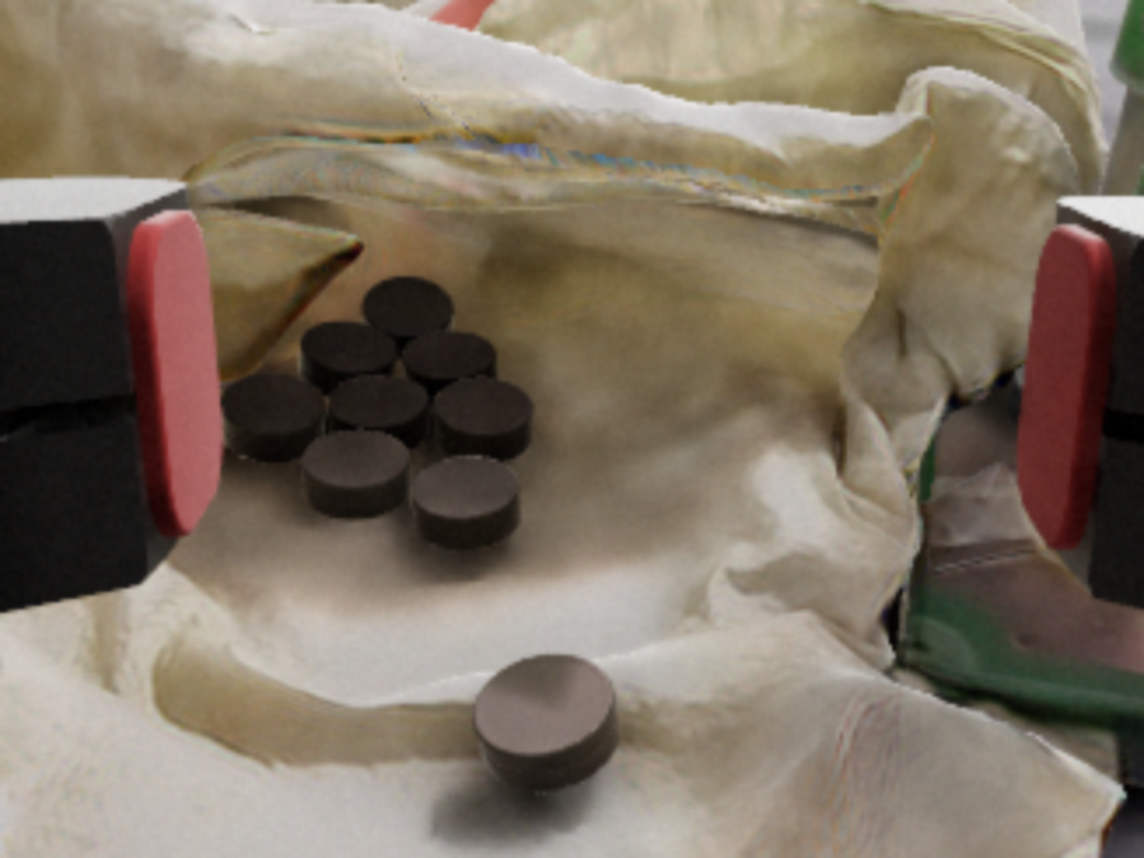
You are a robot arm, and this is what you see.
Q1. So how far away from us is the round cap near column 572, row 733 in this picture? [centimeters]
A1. 29.3 centimetres from the camera.

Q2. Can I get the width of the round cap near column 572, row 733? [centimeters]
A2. I'd estimate 3.4 centimetres.

